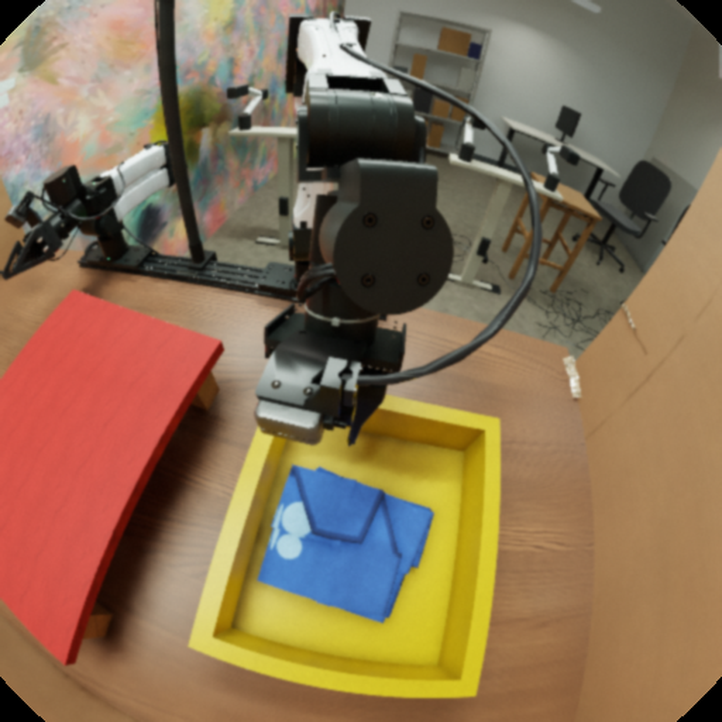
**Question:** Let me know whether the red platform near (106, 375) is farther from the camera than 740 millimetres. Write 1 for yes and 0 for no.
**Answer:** 0

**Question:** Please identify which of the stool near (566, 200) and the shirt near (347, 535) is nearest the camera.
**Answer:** the shirt

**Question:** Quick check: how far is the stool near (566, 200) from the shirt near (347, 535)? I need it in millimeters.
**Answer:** 2012 millimetres

